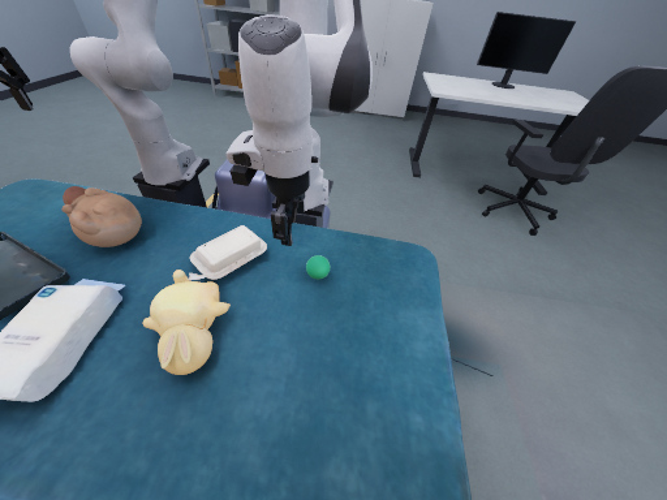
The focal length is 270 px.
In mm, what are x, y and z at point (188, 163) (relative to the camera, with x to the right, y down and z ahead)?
(-532, -317, 993)

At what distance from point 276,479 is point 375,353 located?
27.6 cm

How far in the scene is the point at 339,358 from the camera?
569 mm

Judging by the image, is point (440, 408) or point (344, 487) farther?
point (440, 408)

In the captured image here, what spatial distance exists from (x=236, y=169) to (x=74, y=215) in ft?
1.604

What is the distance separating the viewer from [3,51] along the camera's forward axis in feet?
1.641

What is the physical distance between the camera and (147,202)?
2.879ft

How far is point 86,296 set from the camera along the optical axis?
54.4 centimetres

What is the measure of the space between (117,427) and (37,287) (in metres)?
0.421

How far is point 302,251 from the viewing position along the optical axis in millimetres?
779

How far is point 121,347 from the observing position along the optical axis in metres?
0.548

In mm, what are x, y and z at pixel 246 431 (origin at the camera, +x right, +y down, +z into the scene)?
(-149, 312, 465)

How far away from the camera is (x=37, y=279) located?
2.095 ft

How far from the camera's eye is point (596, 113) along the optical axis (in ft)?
5.020

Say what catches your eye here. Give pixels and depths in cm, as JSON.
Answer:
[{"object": "green ball", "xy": [318, 262], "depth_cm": 67.7}, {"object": "white soft pack", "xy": [41, 352], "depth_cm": 46.2}, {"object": "yellow plush toy", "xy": [184, 353], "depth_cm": 46.8}, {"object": "brown plush toy", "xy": [112, 222], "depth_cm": 67.0}]

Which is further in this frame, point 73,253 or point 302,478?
point 73,253

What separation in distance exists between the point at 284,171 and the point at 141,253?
559 mm

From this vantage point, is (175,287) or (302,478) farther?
(175,287)
